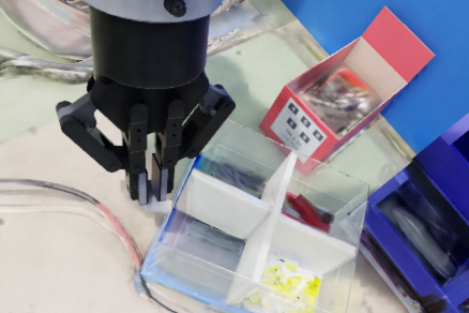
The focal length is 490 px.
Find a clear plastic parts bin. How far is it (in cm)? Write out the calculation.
Pixel: (252, 214)
Edge pixels: (175, 194), (353, 275)
Span in the image = √((353 − 175)² + (275 − 194)²) = 196 px
True span ≈ 20.2 cm
Distance from the camera = focal length × true span / span in the image = 490 × 20.2 / 196 = 50.5 cm
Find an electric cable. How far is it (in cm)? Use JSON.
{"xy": [137, 284], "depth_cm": 49.5}
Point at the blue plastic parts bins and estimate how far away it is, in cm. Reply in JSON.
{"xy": [373, 230], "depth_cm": 55.4}
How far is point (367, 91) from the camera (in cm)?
67.0
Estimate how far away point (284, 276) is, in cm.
52.9
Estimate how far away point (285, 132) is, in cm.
62.8
